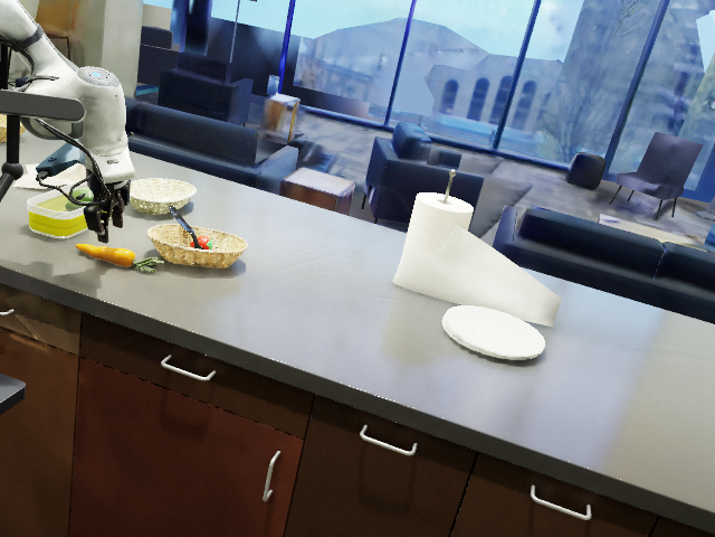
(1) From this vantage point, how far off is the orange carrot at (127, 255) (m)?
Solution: 1.41
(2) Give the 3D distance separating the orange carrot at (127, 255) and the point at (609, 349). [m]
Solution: 1.12
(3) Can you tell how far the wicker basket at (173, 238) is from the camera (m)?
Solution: 1.56
